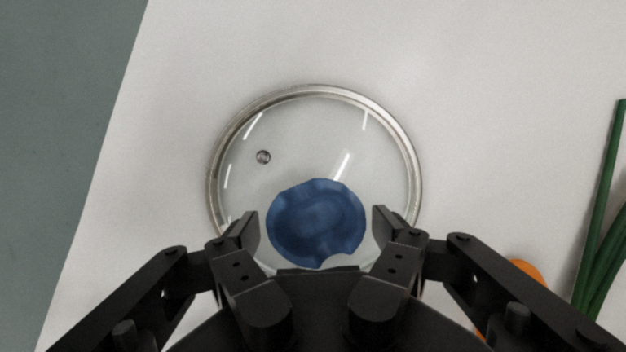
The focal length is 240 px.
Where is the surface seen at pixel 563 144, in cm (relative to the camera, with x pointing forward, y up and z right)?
(18.9, 2.5, 20.1)

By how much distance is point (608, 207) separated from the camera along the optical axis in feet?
0.664

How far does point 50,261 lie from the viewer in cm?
103.8

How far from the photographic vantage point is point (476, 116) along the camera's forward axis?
18.3cm

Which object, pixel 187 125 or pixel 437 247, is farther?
pixel 187 125

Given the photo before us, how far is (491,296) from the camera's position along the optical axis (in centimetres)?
7.7

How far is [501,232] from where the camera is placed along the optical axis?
0.678 feet

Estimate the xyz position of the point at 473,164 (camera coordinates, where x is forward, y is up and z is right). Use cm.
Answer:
(19.2, 1.0, 13.1)

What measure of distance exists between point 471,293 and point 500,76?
165 mm

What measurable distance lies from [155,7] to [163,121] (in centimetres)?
7.7

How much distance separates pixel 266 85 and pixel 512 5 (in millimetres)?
183

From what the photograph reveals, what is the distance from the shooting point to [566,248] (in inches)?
8.31

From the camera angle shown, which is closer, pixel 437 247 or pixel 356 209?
pixel 437 247

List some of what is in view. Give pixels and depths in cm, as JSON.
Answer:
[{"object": "green onion", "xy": [595, 267], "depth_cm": 19.8}]

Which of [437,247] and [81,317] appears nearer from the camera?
[437,247]

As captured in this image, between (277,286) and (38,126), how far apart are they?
1.356 meters

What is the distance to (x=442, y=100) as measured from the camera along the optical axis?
180 millimetres

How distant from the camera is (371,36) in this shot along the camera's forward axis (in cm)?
16.9
